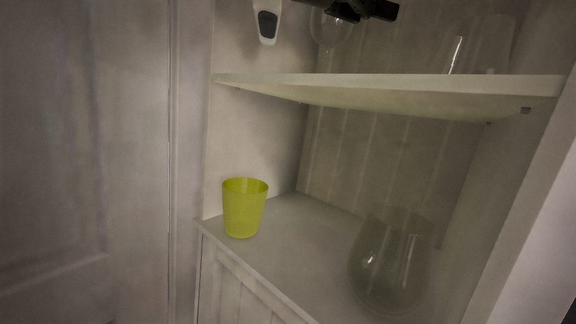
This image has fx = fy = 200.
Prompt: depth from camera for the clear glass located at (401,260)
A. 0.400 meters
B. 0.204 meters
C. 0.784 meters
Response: B

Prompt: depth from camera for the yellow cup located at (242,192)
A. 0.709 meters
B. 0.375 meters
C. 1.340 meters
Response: B

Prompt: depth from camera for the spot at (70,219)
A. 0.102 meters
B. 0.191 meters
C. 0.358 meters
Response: C

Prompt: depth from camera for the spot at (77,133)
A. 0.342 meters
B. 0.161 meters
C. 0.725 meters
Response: A

